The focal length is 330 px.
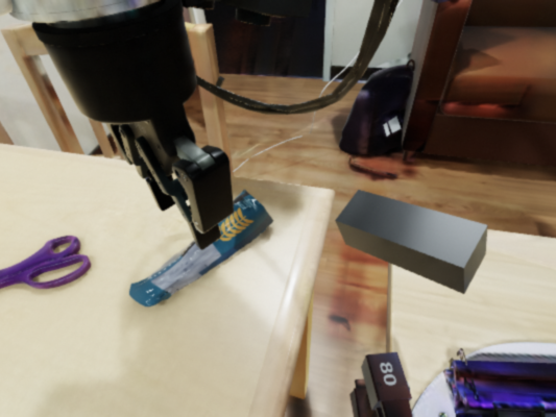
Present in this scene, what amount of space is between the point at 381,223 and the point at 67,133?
3.168 feet

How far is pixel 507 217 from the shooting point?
135.1 cm

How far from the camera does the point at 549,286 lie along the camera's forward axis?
0.967ft

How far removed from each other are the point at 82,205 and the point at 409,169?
57.74 inches

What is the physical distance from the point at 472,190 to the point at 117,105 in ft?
5.223

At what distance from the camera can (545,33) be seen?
1.463m

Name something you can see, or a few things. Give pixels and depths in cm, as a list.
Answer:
- snack bar wrapper [177,270]: 31.7 cm
- rucksack [391,90]: 152.0 cm
- purple scissors [64,259]: 35.0 cm

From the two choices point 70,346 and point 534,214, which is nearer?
point 70,346

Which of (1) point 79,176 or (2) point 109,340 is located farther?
(1) point 79,176

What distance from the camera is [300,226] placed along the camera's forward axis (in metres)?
0.375

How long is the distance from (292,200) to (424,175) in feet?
4.345

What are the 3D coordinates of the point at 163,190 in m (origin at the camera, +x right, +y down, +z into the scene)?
(-0.080, -0.013, 0.225)

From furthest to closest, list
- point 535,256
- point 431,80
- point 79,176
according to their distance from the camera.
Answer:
point 431,80, point 79,176, point 535,256

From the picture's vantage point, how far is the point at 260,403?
0.836 feet

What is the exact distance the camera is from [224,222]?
1.117 feet

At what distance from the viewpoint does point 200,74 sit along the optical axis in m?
0.612

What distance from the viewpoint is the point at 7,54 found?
1.191 meters

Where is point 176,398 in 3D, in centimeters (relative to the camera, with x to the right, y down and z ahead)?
(-8.1, 15.2, 26.0)
